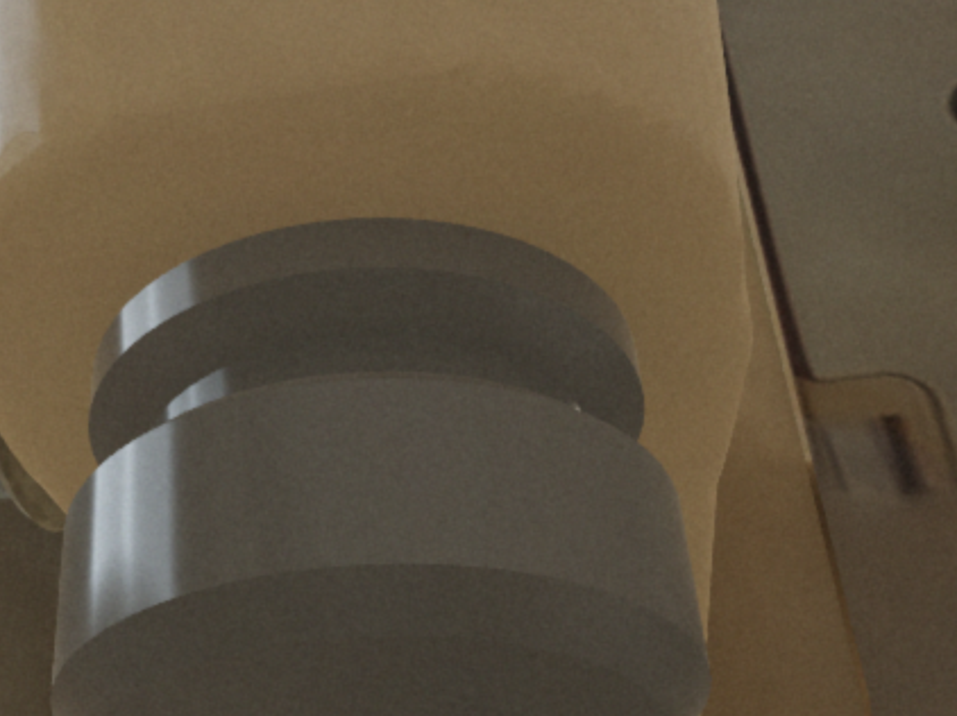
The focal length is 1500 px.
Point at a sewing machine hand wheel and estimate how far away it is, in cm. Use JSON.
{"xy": [429, 558], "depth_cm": 14.1}
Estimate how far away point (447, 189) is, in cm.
16.9
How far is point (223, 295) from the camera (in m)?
0.166
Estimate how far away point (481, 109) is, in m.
0.159
